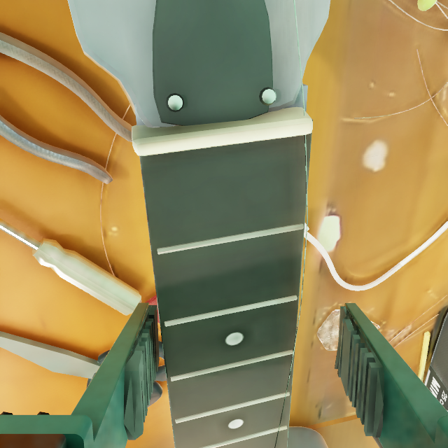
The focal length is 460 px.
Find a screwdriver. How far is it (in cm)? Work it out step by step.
Location: (99, 284)
Edges: (60, 277), (75, 252)
Span in pixels = √((75 - 60)² + (277 - 252)²) = 29 px
Physical span ≈ 1.5 cm
Distance from the camera = focal length · physical span / span in pixels = 460 · 1.5 / 29 = 23.8 cm
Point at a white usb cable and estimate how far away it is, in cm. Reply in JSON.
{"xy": [423, 246], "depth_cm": 31.4}
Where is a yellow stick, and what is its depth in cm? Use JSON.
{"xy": [422, 360], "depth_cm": 39.0}
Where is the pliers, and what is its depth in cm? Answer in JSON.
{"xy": [13, 48], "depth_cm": 18.1}
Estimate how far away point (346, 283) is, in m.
0.314
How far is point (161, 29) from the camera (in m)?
0.107
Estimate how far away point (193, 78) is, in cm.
11.2
